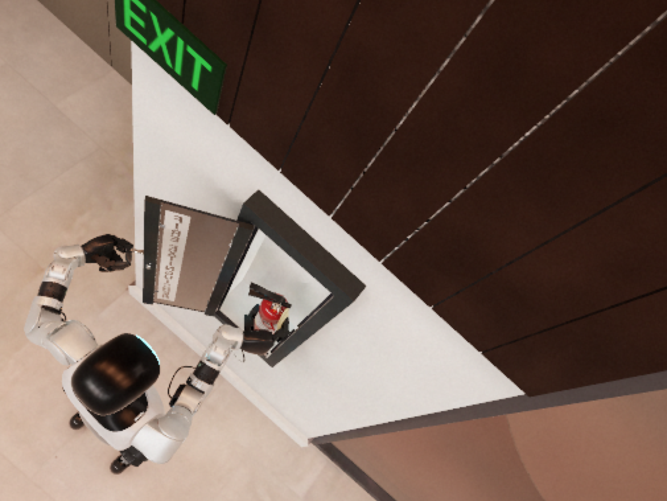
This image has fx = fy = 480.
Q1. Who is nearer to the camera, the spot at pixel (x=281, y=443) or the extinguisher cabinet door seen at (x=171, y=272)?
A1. The extinguisher cabinet door seen at (x=171, y=272)

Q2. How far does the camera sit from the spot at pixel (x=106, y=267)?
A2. 4.0 feet

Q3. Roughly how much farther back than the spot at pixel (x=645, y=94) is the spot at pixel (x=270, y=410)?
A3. 5.0 feet

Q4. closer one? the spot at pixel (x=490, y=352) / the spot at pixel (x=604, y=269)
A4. The spot at pixel (x=604, y=269)

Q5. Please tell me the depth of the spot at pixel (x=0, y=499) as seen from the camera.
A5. 5.3 feet

